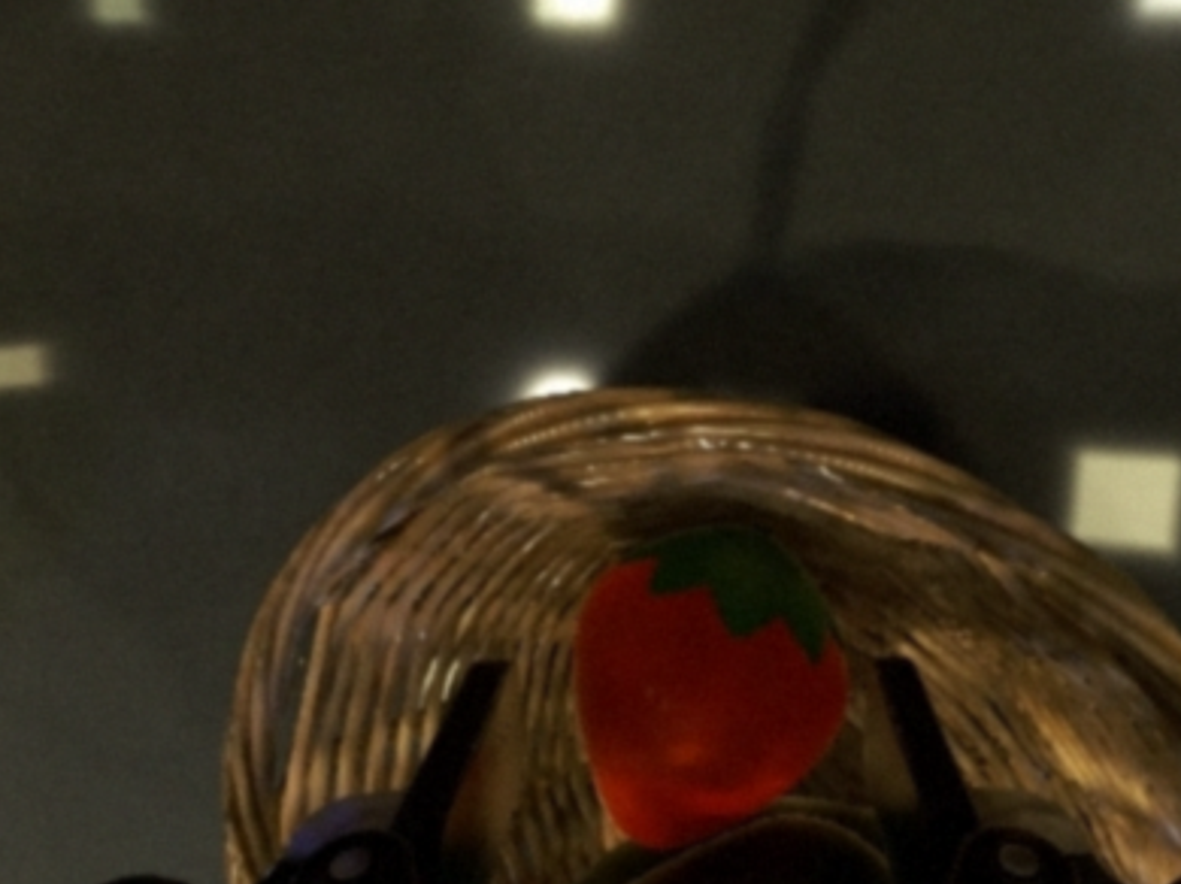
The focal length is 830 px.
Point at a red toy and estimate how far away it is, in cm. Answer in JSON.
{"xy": [737, 725], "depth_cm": 11.5}
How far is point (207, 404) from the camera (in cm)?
18.4
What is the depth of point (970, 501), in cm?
9.0
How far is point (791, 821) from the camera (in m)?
0.125
